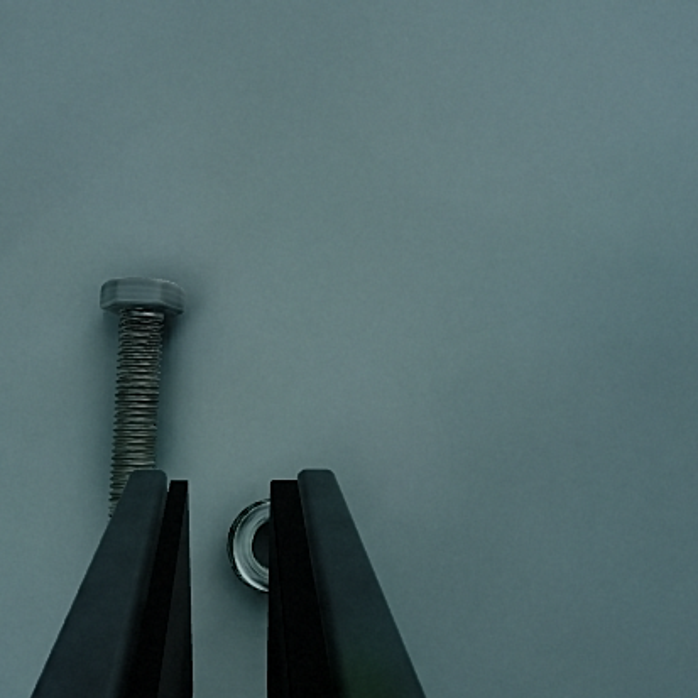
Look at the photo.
The fingertips would come level with pixel (174, 404) after a forward move of 0.09 meters.
The fingertips would come level with the dark grey metal bolt at (134, 298) after a forward move of 0.08 meters.
To touch pixel (646, 207), the robot must shift its gripper 0.10 meters right, 0.03 meters up and 0.11 meters forward.
The gap from the gripper tips to pixel (80, 203) is around 0.12 meters.
To bring the tool in line with the dark grey metal bolt at (134, 298), nudge it left.
From the hand's current position, pixel (174, 404) is to the left.
